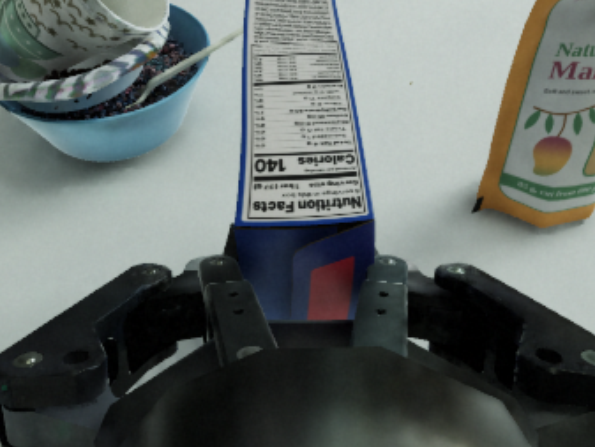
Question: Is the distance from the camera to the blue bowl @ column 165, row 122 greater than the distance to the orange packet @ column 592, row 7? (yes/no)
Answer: Yes.

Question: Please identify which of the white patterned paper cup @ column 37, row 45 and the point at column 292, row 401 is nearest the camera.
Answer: The point at column 292, row 401.

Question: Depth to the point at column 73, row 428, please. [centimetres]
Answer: 11.2 cm.

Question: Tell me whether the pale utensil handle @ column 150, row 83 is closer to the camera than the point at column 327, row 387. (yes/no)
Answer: No.

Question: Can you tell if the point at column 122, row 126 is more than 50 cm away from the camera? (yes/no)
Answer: No.

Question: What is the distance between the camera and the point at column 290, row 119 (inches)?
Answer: 7.0 in.

